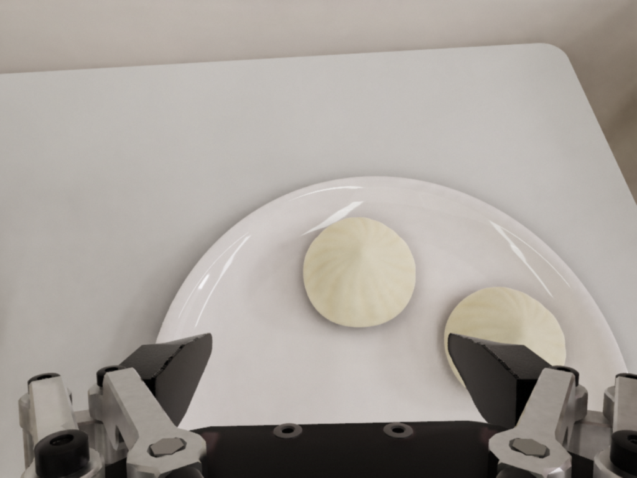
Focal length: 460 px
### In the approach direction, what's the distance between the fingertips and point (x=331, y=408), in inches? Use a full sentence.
The gripper's remaining advance to be level with point (x=331, y=408) is 5.0 inches.

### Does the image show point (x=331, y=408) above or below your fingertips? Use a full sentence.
Point (x=331, y=408) appears below the fingertips in the image.

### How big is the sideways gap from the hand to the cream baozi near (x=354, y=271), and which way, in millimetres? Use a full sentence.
The lateral offset of the cream baozi near (x=354, y=271) from the gripper fingertips is 20 millimetres to the right.

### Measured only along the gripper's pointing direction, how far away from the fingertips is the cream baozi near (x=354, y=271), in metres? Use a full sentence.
The approach-axis offset between the TCP and the cream baozi near (x=354, y=271) is 0.130 metres.

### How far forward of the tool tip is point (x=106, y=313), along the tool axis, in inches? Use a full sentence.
The gripper's remaining advance to be level with point (x=106, y=313) is 6.6 inches.

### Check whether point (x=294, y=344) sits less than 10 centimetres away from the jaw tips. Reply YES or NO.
NO.

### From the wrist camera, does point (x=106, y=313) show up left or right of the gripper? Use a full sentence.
Point (x=106, y=313) lies to the gripper's left.

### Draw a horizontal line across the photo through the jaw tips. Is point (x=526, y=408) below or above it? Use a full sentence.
In the photo, point (x=526, y=408) is below the jaw tips.

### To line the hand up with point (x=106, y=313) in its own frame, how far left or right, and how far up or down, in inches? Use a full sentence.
Aligning the claw with point (x=106, y=313) in the gripper's own frame takes 6.5 inches to the left and 1.4 inches down.

